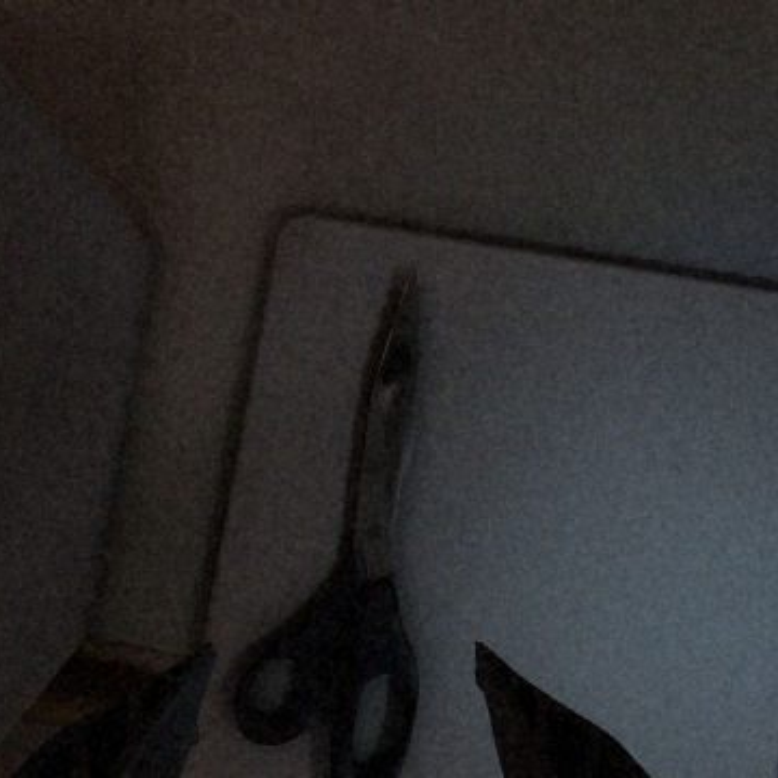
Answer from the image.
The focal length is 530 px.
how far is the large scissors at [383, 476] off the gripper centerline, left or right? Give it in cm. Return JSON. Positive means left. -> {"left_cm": -1.3}
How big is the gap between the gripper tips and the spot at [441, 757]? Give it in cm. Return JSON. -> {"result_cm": 15.7}
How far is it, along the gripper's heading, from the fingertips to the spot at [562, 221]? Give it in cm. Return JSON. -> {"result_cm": 16.2}
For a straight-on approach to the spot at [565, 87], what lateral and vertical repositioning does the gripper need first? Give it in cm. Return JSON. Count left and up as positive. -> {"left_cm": -10.7, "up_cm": 19.9}
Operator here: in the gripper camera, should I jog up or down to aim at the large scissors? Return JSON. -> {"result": "up"}
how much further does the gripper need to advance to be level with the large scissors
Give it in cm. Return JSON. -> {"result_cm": 11.5}
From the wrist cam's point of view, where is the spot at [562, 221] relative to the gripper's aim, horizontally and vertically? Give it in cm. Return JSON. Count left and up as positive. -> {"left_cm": -10.5, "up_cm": 13.1}
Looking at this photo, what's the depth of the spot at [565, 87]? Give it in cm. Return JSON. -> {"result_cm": 27.4}
